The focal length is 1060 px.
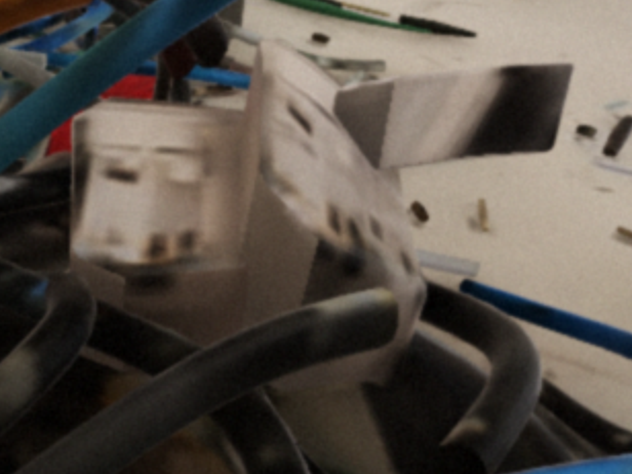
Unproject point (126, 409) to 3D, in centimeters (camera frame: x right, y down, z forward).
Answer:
(-1.7, 1.5, 9.7)

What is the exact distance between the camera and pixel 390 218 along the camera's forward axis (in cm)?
14.8

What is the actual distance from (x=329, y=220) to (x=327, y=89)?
3.0 cm

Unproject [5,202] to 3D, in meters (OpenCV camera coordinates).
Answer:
(-0.049, -0.005, 0.162)

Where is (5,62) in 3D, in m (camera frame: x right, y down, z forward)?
(-0.058, -0.033, 0.192)

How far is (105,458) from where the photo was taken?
0.096 metres

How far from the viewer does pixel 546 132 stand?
0.161 metres

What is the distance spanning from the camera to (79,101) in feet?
0.371

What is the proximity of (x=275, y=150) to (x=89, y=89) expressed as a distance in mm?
29

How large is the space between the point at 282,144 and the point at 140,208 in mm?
22

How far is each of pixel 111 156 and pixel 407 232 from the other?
4.3 cm

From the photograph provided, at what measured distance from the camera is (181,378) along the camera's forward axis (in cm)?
9.9

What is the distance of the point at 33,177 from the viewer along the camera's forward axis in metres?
0.167

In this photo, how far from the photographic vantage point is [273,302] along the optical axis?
13.5cm

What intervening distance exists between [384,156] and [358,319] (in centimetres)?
5.0

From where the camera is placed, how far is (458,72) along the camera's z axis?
0.150m

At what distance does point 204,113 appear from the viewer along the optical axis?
0.530 ft
